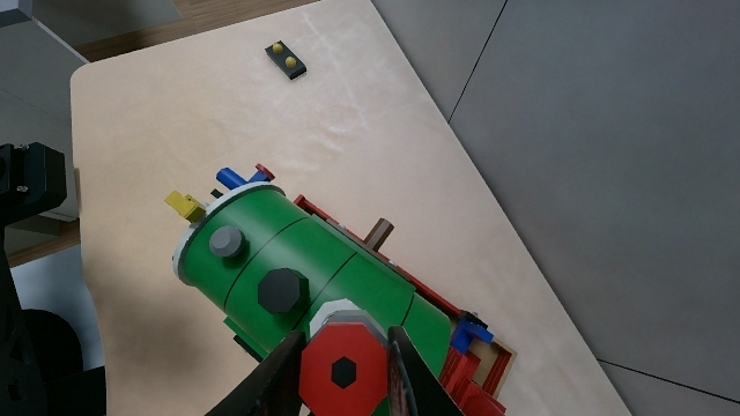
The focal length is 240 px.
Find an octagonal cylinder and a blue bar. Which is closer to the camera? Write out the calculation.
Octagonal cylinder: at (333, 364), depth ≈ 7.8 cm
Blue bar: at (464, 336), depth ≈ 26.7 cm
Depths: 7.8 < 26.7
Closer to the camera: octagonal cylinder
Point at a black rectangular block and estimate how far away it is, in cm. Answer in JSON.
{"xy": [297, 69], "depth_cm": 44.0}
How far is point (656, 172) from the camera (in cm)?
19.0
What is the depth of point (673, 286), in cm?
20.7
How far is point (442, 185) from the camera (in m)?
0.38
